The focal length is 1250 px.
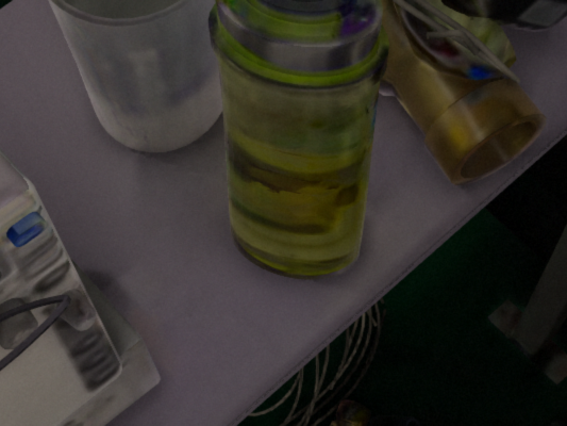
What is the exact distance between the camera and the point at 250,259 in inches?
27.68

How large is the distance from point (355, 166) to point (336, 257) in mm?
95

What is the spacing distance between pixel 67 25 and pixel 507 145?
26.5 cm

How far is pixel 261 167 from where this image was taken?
23.71 inches

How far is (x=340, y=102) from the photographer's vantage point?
540mm

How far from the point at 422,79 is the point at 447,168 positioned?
0.172 feet

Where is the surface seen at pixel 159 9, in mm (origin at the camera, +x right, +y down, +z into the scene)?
(-76, -125, 766)

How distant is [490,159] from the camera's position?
0.727 meters

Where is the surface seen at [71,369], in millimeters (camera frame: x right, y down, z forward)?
(-95, 70, 563)

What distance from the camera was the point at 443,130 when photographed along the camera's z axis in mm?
689

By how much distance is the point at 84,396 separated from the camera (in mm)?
584

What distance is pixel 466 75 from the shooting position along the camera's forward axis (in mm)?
688

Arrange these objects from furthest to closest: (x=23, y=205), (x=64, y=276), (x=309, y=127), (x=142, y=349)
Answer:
(x=142, y=349)
(x=309, y=127)
(x=64, y=276)
(x=23, y=205)

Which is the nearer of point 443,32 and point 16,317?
point 16,317

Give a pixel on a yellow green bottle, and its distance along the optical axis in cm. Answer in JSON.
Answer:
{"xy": [307, 166], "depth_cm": 58.8}

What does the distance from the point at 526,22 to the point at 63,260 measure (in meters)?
0.308

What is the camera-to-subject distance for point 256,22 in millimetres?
504

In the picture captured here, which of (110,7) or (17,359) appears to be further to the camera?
(110,7)
